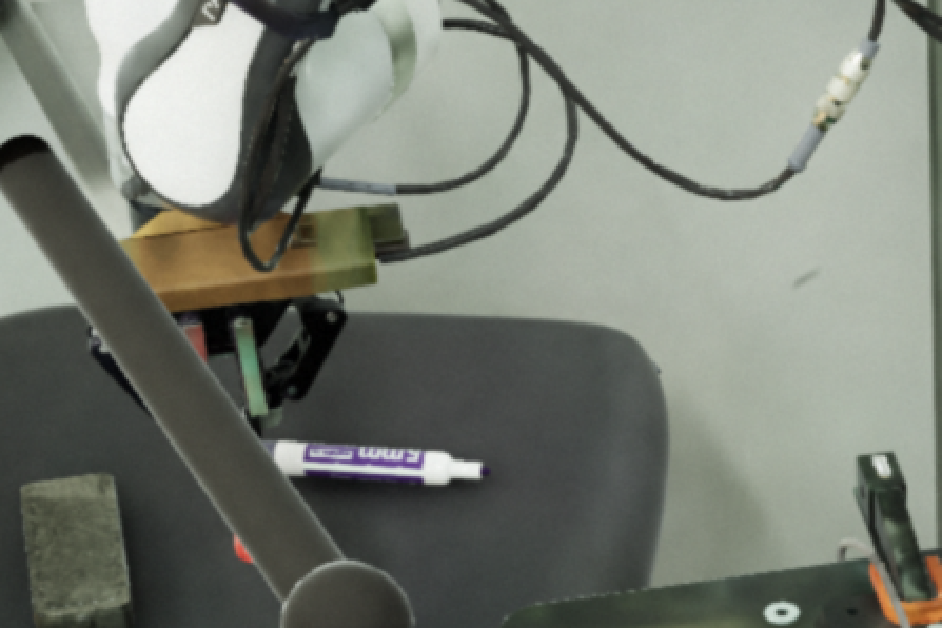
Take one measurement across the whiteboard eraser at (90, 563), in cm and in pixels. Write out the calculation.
True span: about 5.0 cm
Opposite edges: (29, 572), (126, 559)
Span in the image = sqrt((126 - 29)^2 + (572 - 559)^2) = 98 px
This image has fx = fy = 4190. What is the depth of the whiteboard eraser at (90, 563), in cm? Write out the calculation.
Distance from the camera = focal length * true span / span in the image = 4190 * 5.0 / 98 = 213.8 cm
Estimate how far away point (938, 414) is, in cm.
270.9
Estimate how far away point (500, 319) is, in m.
2.353
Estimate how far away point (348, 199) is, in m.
2.552
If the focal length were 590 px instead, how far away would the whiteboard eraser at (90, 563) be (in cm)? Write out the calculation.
Distance from the camera = focal length * true span / span in the image = 590 * 5.0 / 98 = 30.1 cm
